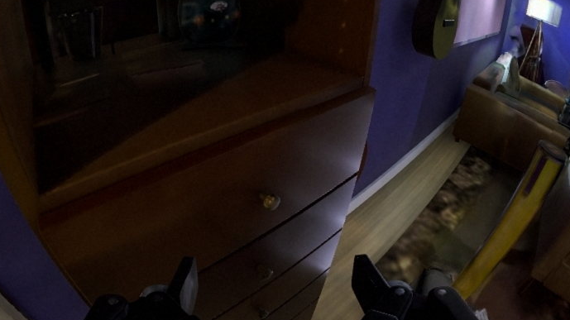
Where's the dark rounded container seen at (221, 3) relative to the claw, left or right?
Left, judging by the image.
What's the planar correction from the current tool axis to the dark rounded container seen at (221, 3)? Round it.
It's 6 cm to the left and 24 cm up in the gripper's frame.
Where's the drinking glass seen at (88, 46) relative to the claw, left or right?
Left, judging by the image.
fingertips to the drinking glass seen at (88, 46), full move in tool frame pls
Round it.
Using the gripper's own axes, the move from the fingertips to the drinking glass seen at (88, 46) is 26 cm to the left, 18 cm up and 25 cm forward.
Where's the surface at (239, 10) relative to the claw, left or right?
Left, judging by the image.
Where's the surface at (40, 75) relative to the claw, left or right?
Left, judging by the image.
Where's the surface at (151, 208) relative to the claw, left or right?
Left, judging by the image.
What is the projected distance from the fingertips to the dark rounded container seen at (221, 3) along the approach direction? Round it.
It's 27 cm.
